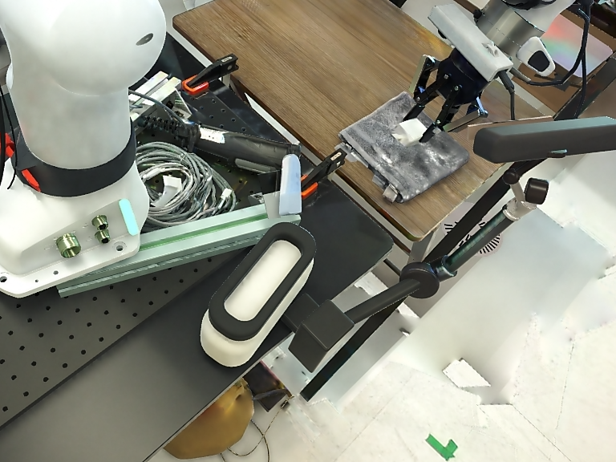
Prompt: Which would the camera see as farther away: the yellow bag located at (x=228, y=412) or the white charger located at (x=411, y=131)?
Response: yellow bag

Prompt: What is the depth value of pixel (x=138, y=338) in centimetres? Just the number.
Response: 68.3

Prompt: Quick one: pixel (x=395, y=13) or pixel (x=439, y=204), which is farther out from the camera?
Response: pixel (x=395, y=13)

Prompt: Camera distance of pixel (x=310, y=34) in centimetres? Just the number.
Response: 107.7

